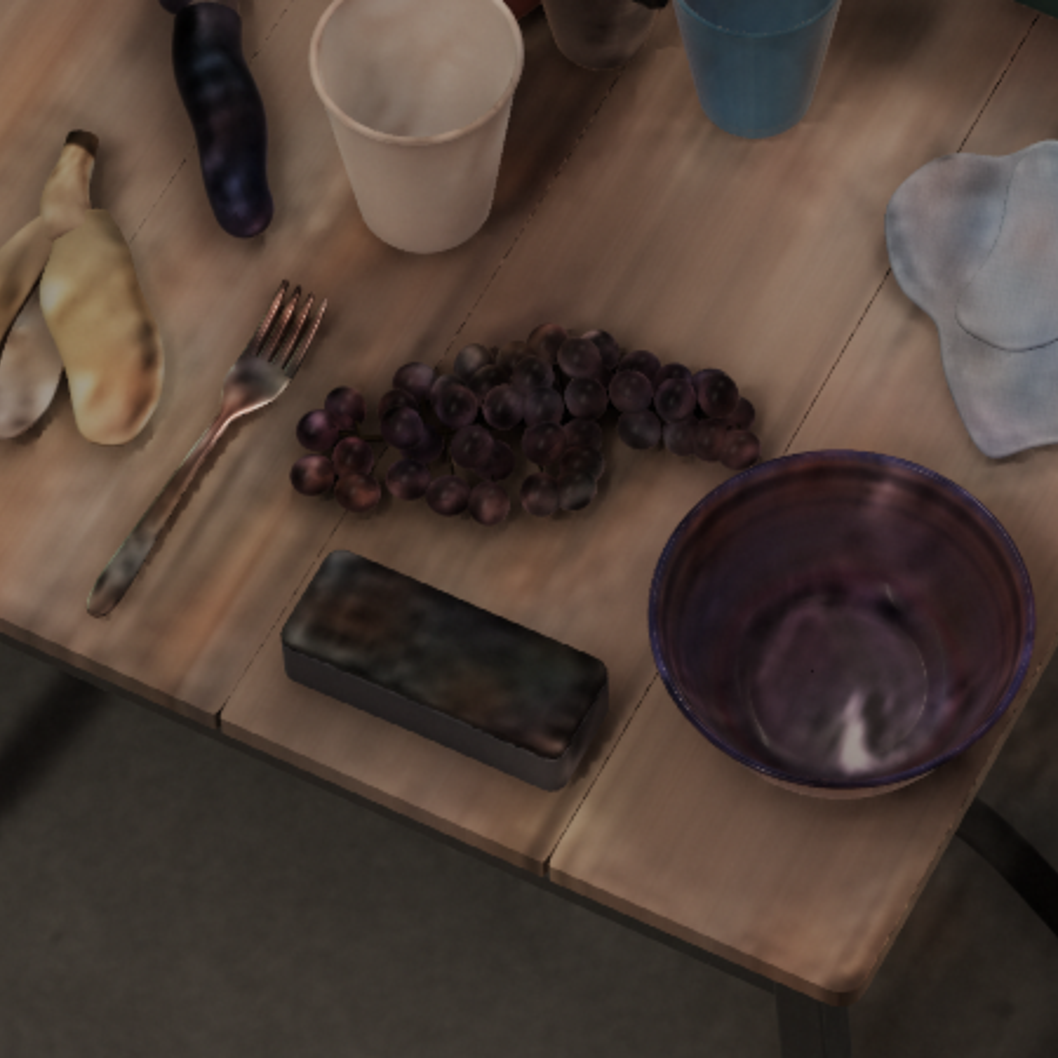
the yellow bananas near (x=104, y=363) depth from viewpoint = 9 feet
